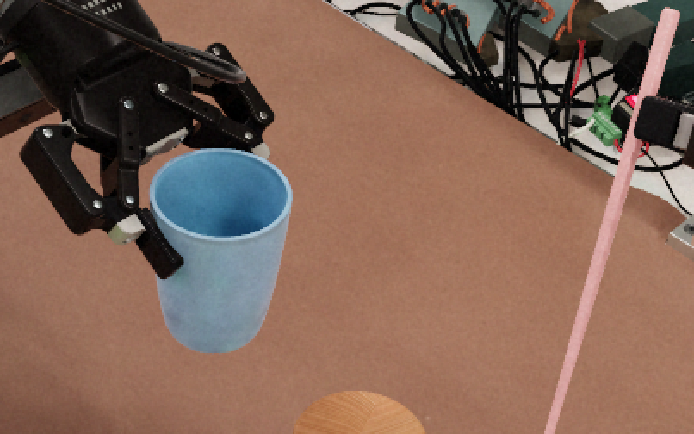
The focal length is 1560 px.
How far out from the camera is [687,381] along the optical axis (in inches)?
46.31

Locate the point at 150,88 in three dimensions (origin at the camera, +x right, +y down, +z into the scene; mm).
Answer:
(-112, -73, 898)

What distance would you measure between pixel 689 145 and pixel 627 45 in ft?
2.80

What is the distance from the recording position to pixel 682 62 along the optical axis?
1.45 meters

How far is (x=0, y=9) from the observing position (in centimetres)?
89.5

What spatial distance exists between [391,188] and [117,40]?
0.48 meters

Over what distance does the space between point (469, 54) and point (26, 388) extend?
22.65 inches

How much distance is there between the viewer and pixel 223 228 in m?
0.94

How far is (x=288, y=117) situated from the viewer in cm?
137.4

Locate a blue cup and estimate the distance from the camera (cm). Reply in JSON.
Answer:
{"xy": [243, 212], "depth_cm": 93.1}

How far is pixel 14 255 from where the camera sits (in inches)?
47.37

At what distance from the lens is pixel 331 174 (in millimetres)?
1320

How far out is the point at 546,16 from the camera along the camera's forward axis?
1.52 meters

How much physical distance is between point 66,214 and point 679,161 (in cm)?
70.8

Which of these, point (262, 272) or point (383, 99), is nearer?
point (262, 272)

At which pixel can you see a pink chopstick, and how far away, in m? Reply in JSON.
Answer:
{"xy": [653, 85], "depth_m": 0.737}

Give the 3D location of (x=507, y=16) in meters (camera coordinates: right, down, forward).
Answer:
(0.153, -0.192, 1.477)
